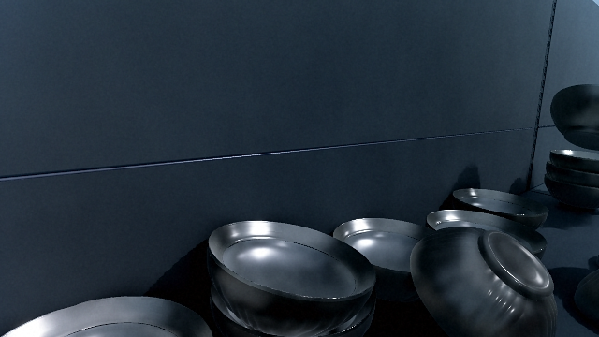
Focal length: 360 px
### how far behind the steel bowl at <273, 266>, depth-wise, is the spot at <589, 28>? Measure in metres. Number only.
0.630

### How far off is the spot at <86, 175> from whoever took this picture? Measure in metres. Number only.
0.211

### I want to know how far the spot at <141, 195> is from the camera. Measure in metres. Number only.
0.234

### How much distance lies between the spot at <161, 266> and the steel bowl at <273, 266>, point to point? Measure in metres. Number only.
0.083

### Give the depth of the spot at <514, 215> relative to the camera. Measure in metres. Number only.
0.441

